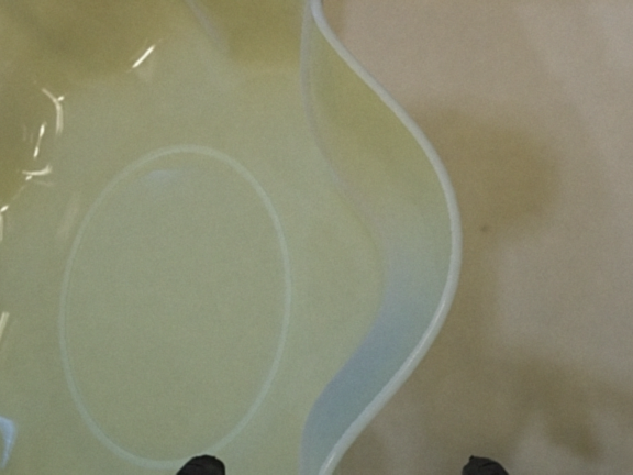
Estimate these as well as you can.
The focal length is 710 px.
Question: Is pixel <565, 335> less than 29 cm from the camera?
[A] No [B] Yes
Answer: B

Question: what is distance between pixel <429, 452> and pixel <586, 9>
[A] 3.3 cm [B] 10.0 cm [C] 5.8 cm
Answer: B

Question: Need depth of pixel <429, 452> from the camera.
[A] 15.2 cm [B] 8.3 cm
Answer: A

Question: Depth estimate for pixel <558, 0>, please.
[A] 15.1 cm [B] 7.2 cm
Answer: A

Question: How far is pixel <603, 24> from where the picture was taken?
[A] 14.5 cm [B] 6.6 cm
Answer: A

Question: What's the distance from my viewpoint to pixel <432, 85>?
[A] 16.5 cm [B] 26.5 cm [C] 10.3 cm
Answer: A

